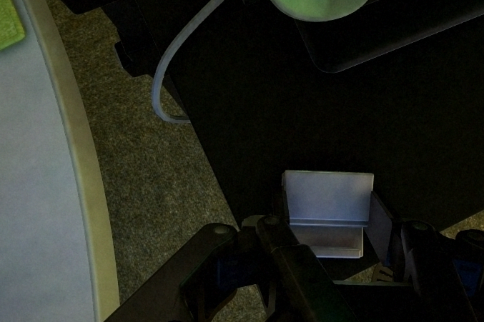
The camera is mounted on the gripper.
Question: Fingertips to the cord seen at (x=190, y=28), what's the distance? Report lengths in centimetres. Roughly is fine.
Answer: Around 11 cm to the cord seen at (x=190, y=28).

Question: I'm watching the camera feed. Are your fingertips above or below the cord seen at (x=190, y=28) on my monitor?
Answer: The fingertips appear below the cord seen at (x=190, y=28) in the 2D image.

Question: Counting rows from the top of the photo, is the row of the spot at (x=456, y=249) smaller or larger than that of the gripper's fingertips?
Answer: The row number is larger for the spot at (x=456, y=249).

